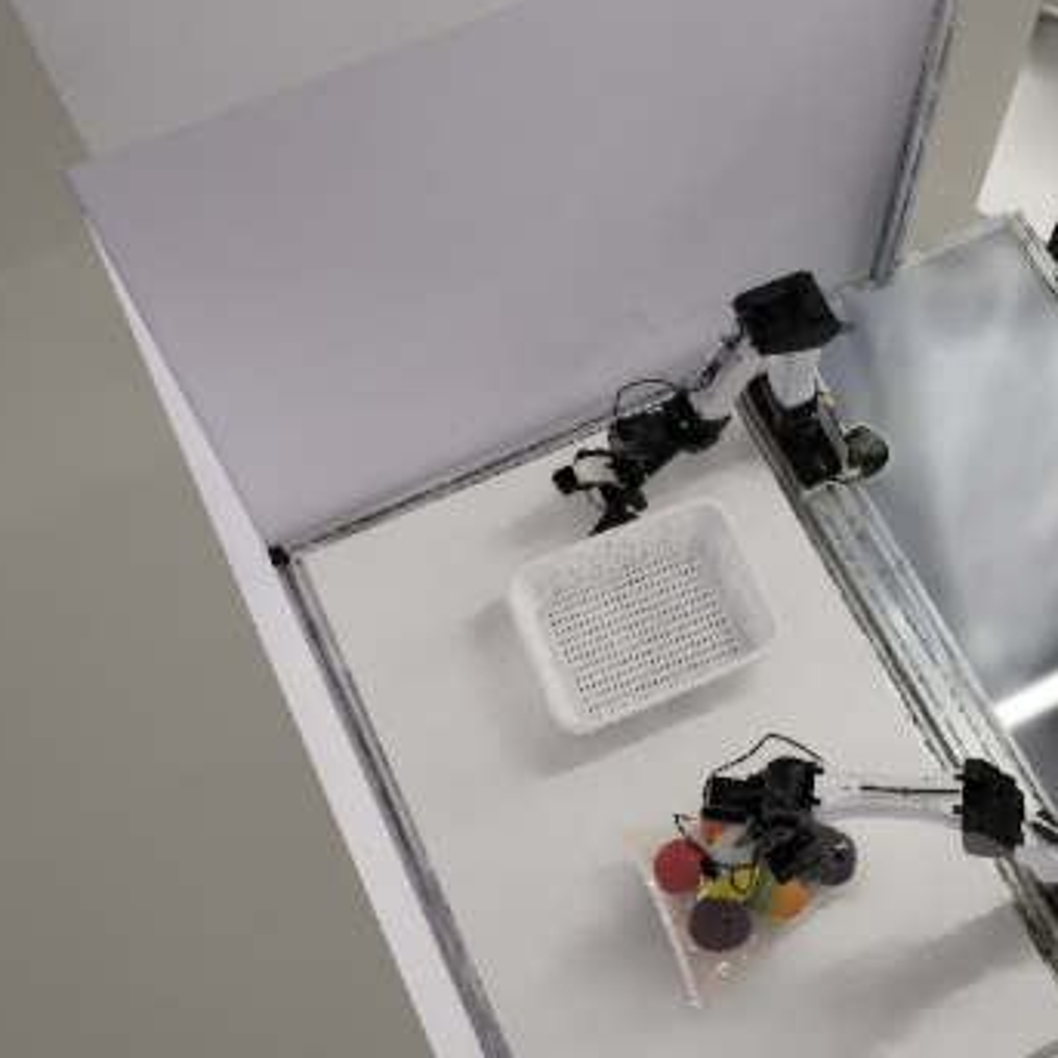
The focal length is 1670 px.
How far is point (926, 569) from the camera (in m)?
2.560
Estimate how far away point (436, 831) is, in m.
2.334
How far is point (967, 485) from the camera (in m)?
2.627
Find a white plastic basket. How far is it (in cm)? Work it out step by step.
Pixel: (701, 544)
Endpoints: (527, 659), (755, 566)
Size in the image = √((755 - 527)² + (659 - 566)²) = 246 px
True size ≈ 35.3 cm
Distance = focal length × true size / size in the image = 1670 × 35.3 / 246 = 239.6 cm
